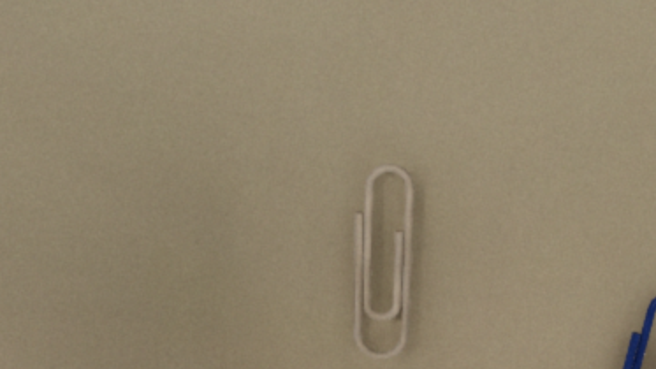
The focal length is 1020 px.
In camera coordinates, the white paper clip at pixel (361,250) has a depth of 5 in.
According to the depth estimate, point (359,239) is 5 in from the camera.
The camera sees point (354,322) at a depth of 5 in.
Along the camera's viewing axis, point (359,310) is 5 in out.
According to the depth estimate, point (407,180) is 5 in from the camera.
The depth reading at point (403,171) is 5 in.
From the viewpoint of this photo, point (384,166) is 5 in away.
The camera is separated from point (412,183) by 5 in.
